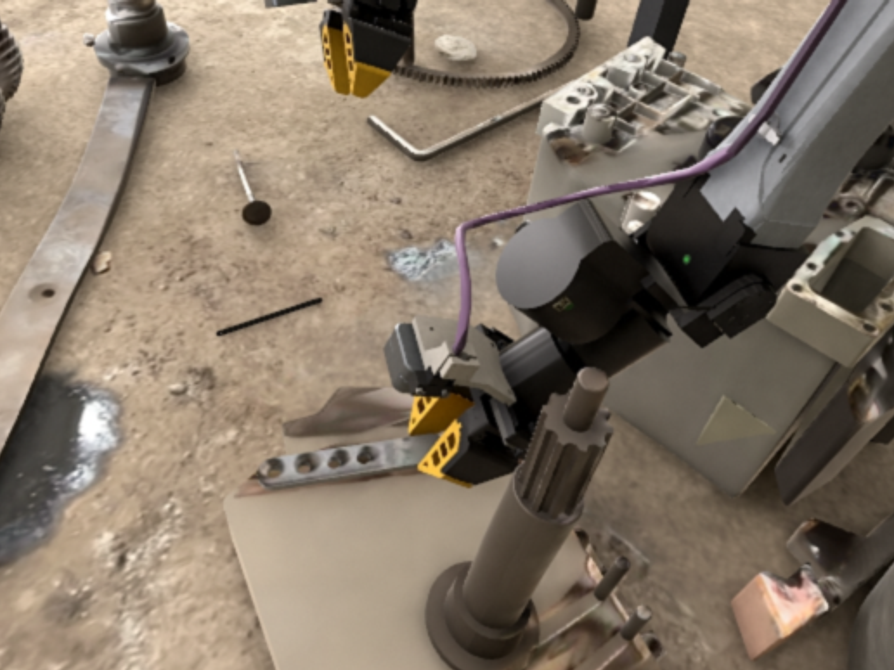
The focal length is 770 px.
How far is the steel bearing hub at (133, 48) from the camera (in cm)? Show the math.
True size ≈ 11.1 cm
Opposite edges: (109, 73), (165, 17)
Apparent size = √((165 − 109)² + (73 − 17)²) = 79 px
Depth = focal length × true size / apparent size = 770 × 11.1 / 79 = 108.2 cm
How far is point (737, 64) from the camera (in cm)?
129.6
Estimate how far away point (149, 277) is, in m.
0.864
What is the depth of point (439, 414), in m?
0.568
